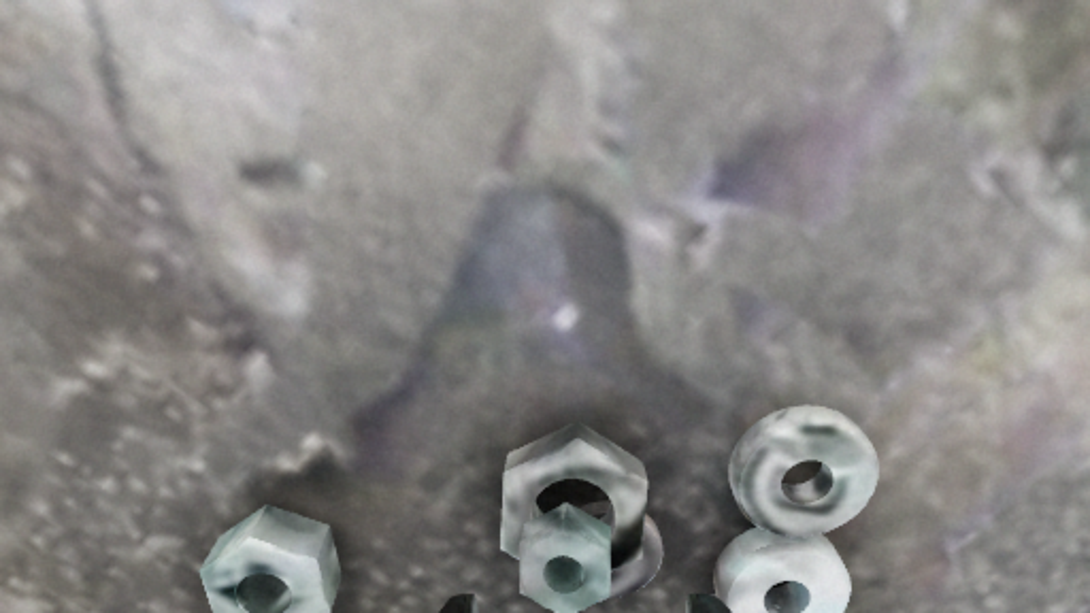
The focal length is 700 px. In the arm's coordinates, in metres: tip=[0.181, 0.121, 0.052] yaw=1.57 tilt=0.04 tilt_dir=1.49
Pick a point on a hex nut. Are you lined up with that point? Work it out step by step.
Hex nut: pixel (577, 577)
Spot straight below the gripper: (573, 592)
Gap right in the picture ≈ 0.000 m
Gap up in the picture ≈ 0.000 m
Picture right, in the arm's axes = (cos(yaw), sin(yaw)) = (cos(1.57), sin(1.57)) = (0.001, 1.000)
Picture up, in the arm's axes = (-sin(yaw), cos(yaw)) = (-1.000, 0.001)
Move = gap right × picture right + gap up × picture up = 0.000 × (0.001, 1.000) + 0.000 × (-1.000, 0.001) = (0.000, 0.000) m
New position = tip + move = (0.181, 0.121) + (0.000, 0.000) = (0.181, 0.121) m
Distance to move = √(0.000² + 0.000²) = 0.000 m
Lined up (within 0.02 m)? 0.000 < 0.02, so yes
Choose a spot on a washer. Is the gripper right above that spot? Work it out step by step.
Washer: pixel (752, 452)
Spot straight below the gripper: (573, 592)
Gap right in the picture ≈ 0.029 m
Gap up in the picture ≈ 0.013 m
Picture right, in the arm's axes = (cos(yaw), sin(yaw)) = (cos(1.57), sin(1.57)) = (0.001, 1.000)
Picture up, in the arm's axes = (-sin(yaw), cos(yaw)) = (-1.000, 0.001)
Move = gap right × picture right + gap up × picture up = 0.029 × (0.001, 1.000) + 0.013 × (-1.000, 0.001) = (-0.013, 0.029) m
New position = tip + move = (0.181, 0.121) + (-0.013, 0.029) = (0.168, 0.150) m
Distance to move = √((-0.013)² + 0.029²) = 0.032 m
Lined up (within 0.02 m)? 0.032 ≥ 0.02, so no
